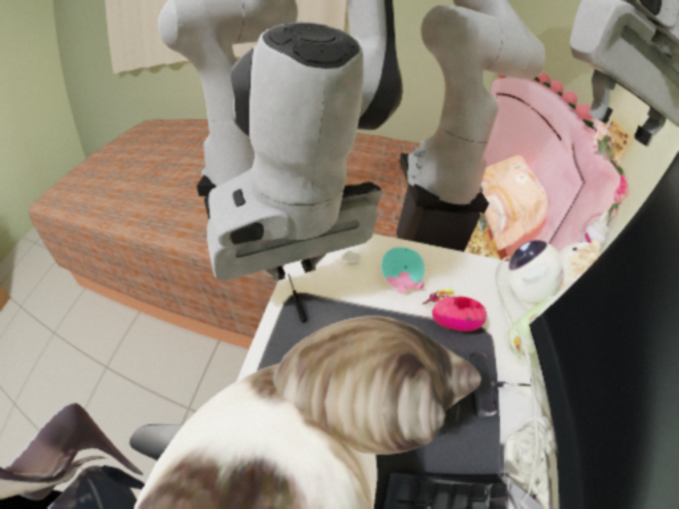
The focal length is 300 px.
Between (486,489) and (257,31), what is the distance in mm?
704

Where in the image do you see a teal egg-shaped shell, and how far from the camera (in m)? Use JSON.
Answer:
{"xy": [393, 259], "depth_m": 0.440}

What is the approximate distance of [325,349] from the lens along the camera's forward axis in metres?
0.19

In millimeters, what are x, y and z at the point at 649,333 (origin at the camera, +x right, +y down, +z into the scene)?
(218, 55, 123)

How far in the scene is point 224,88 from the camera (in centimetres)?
42.7

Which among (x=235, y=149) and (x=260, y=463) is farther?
(x=235, y=149)

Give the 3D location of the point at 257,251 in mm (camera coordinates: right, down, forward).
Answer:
(-86, -4, 308)

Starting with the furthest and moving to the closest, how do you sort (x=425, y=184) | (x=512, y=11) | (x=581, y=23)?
(x=425, y=184), (x=512, y=11), (x=581, y=23)

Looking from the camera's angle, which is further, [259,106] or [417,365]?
[259,106]

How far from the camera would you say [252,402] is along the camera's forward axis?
0.18 metres

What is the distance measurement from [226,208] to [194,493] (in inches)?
8.98

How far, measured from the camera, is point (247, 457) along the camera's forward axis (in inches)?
5.71

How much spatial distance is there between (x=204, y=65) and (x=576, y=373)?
24.56 inches

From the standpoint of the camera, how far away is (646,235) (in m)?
0.14

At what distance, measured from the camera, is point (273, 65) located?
158mm

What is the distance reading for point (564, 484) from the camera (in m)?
0.14

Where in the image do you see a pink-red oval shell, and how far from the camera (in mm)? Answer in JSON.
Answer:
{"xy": [452, 318], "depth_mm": 357}

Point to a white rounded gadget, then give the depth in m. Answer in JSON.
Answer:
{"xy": [529, 284], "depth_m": 0.396}

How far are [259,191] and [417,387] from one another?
0.20 metres

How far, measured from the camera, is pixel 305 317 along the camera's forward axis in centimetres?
38.1
